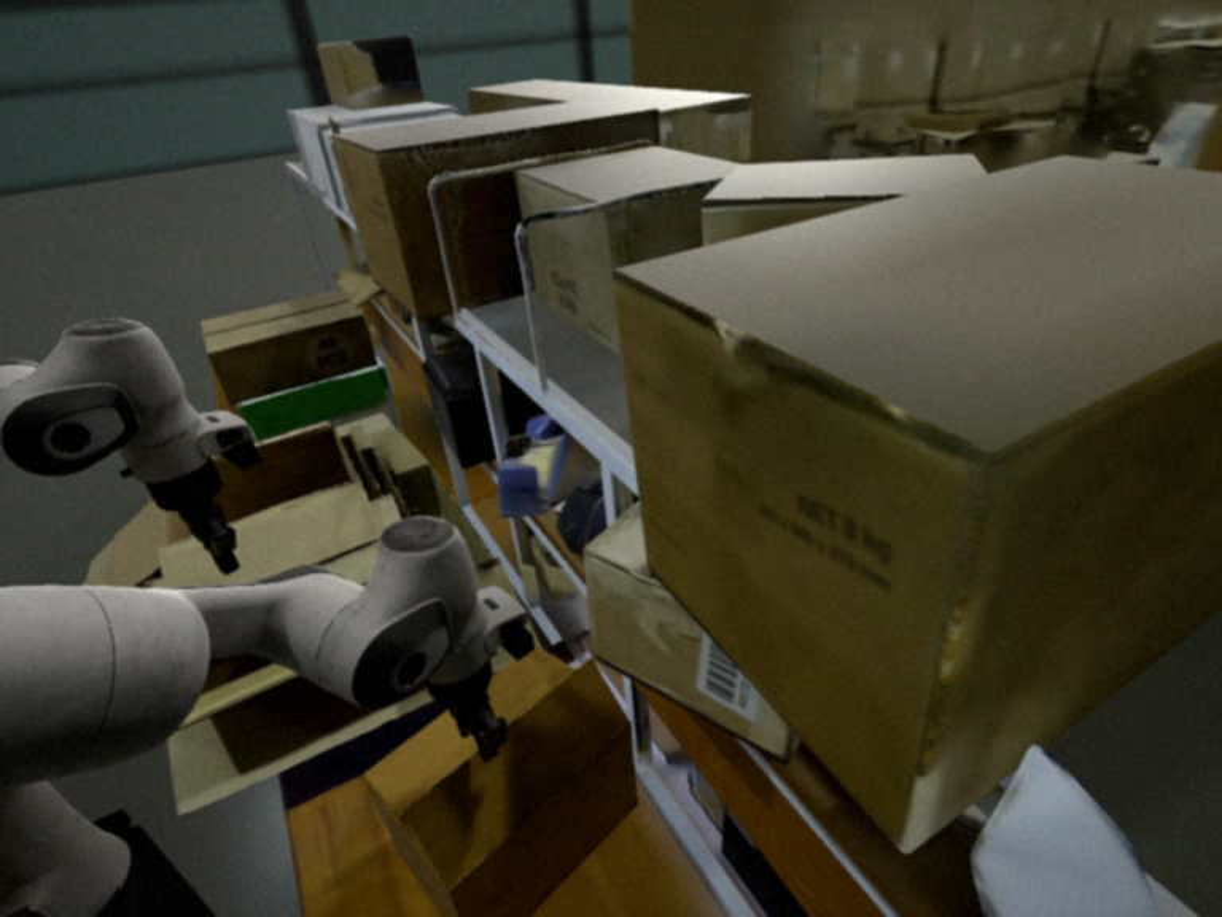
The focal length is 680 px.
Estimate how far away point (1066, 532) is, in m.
0.30
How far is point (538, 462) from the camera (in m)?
1.12
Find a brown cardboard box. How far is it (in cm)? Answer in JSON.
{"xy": [1004, 543], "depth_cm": 27.7}
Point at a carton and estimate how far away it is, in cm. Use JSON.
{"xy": [393, 247], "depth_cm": 113.5}
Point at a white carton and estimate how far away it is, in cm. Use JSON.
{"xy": [312, 150], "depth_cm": 210.8}
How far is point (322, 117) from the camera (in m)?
2.04
